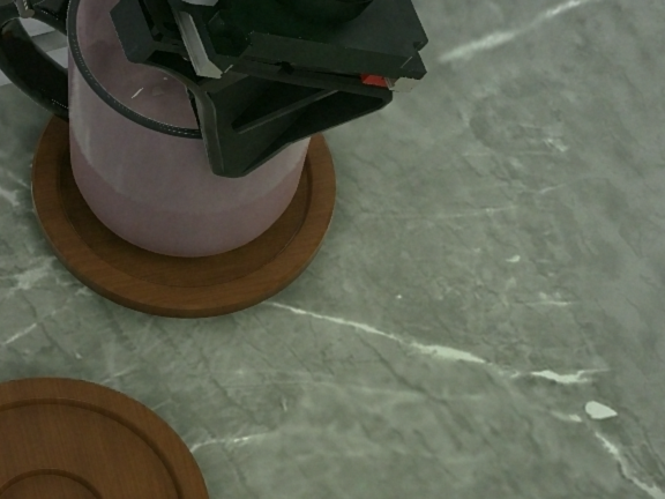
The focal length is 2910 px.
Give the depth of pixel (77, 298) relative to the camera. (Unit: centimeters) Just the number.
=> 102.1
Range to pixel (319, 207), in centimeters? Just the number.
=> 104.1
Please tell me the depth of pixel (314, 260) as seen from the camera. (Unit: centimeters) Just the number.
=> 103.9
